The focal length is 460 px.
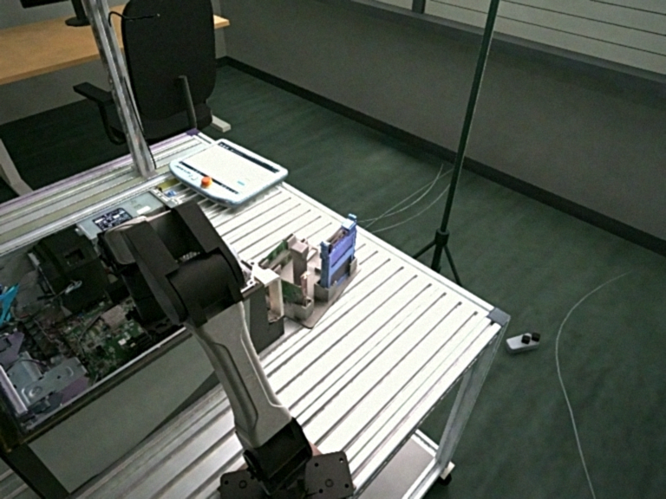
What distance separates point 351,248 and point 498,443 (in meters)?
1.078

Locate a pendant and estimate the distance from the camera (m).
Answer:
[226, 169], 1.352 m

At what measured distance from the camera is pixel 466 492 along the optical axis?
4.994 ft

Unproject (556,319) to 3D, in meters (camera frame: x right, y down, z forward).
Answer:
(0.998, 0.312, 2.075)

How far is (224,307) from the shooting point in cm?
55.5

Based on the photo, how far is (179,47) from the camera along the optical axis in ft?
6.837

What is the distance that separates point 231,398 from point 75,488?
1.117ft

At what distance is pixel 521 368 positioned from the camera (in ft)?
6.168

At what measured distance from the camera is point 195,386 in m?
0.819

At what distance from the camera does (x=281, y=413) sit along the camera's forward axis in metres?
0.620

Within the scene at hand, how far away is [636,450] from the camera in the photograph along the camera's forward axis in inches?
64.36

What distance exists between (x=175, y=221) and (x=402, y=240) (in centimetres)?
197.4

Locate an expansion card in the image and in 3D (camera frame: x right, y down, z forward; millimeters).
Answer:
(293, 292), at (-81, 88, 954)

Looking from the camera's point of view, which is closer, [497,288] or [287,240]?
[287,240]

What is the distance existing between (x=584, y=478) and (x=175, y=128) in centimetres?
228.0

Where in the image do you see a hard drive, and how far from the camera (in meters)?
(340, 247), 0.965 meters

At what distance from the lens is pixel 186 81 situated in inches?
84.92

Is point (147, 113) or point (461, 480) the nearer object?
point (461, 480)

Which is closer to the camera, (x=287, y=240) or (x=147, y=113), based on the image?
(x=287, y=240)

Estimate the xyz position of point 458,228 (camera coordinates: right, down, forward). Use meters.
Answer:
(0.687, -0.116, 2.544)
